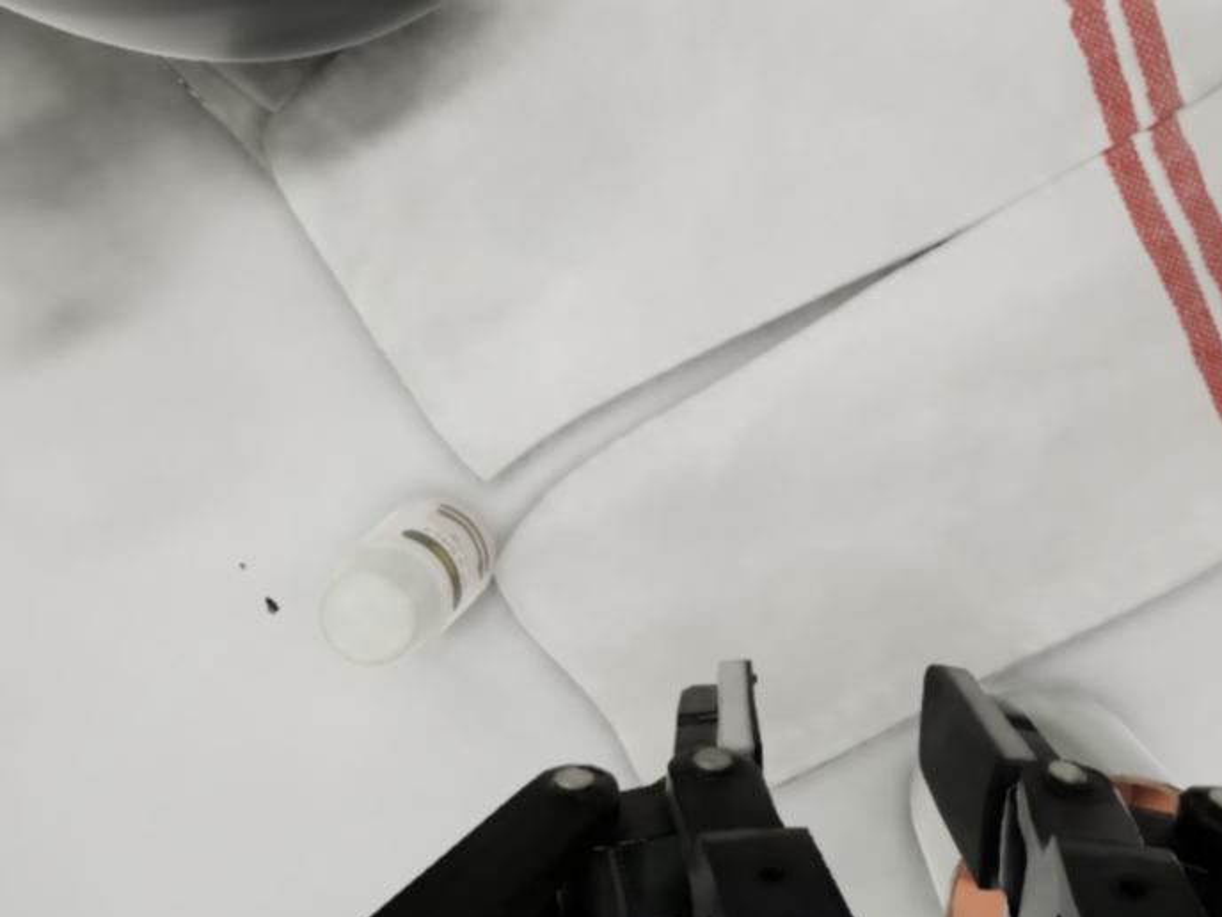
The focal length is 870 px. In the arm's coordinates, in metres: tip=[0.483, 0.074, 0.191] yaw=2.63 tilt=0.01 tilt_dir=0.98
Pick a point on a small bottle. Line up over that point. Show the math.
Small bottle: at (439, 526)
Going straight down, the gripper lands at: (775, 517)
Error right in the picture ≈ -0.113 m
Error up in the picture ≈ -0.001 m
Picture right, in the arm's axes = (cos(yaw), sin(yaw)) = (cos(2.63), sin(2.63)) = (-0.872, 0.490)
Picture up, in the arm's axes = (-sin(yaw), cos(yaw)) = (-0.490, -0.872)
Move = error right × picture right + error up × picture up = -0.113 × (-0.872, 0.490) + (-0.001) × (-0.490, -0.872) = (0.099, -0.054) m
Target = tip + move = (0.483, 0.074) + (0.099, -0.054) = (0.582, 0.020) m
Length of the move = √(0.099² + (-0.054)²) = 0.113 m
Lined up already (within 0.02 m)? 0.113 ≥ 0.02, so no
